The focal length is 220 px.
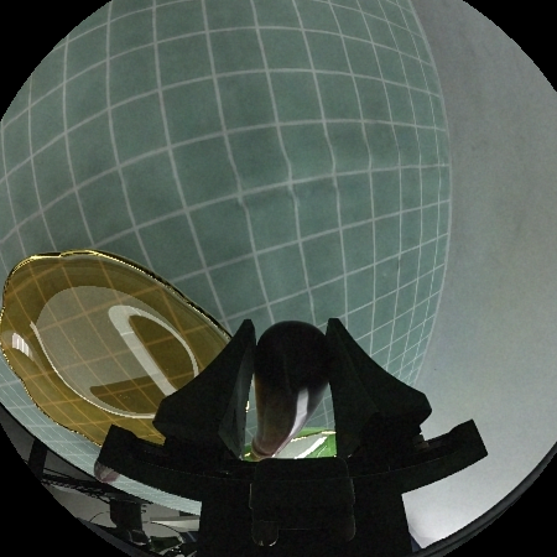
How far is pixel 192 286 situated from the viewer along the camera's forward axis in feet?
0.538

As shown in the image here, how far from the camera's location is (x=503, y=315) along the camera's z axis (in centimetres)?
19.5

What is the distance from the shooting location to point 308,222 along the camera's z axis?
0.573ft

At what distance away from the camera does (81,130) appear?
0.290 ft

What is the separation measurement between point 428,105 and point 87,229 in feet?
1.175

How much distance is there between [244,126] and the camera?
0.130m

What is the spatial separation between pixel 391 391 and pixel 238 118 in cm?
17.6

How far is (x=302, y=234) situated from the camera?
0.177 metres

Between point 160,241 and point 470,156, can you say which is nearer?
point 160,241

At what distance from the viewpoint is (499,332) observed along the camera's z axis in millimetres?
204

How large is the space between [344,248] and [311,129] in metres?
0.107

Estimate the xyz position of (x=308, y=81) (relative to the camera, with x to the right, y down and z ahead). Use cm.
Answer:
(2.2, -15.5, 12.6)

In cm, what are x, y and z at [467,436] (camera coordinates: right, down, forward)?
(7.0, 6.0, 4.7)

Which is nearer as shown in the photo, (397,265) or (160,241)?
(160,241)

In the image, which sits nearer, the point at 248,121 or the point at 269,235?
the point at 248,121

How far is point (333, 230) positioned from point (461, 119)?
249 mm

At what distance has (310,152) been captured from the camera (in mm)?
150
